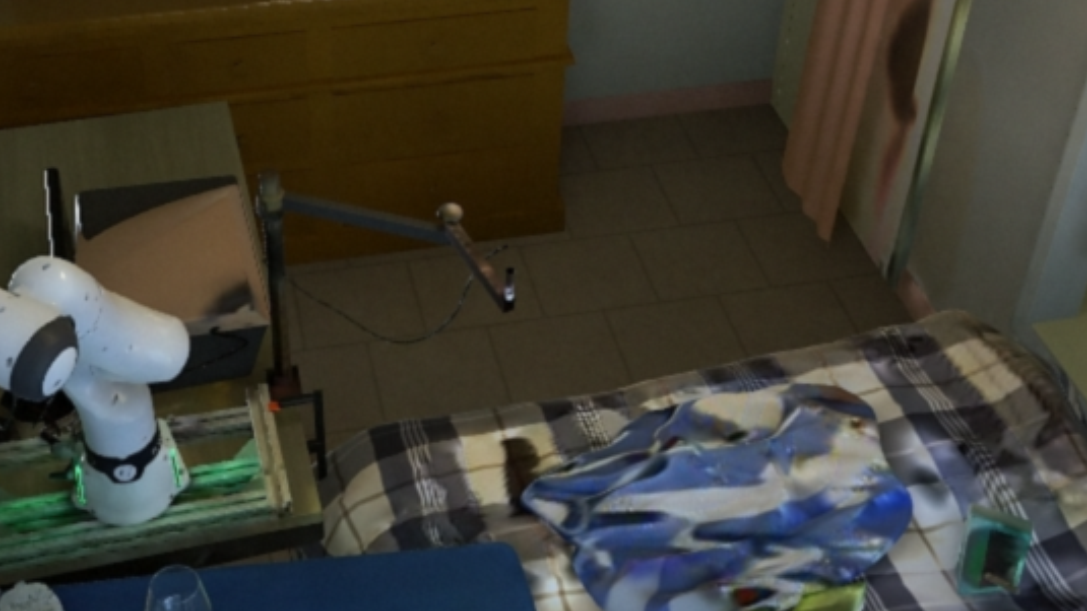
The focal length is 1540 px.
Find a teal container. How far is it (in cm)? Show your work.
Location: (982, 557)
Opposite edges: (959, 546), (1023, 561)
Apparent span = √((1023 − 959)² + (561 − 546)²) = 66 px
True span ≈ 9.9 cm
Distance from the camera = focal length × true span ÷ apparent span = 1540 × 9.9 ÷ 66 = 231.0 cm
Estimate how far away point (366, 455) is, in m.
2.742
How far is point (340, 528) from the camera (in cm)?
264.7
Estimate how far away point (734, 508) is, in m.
2.570
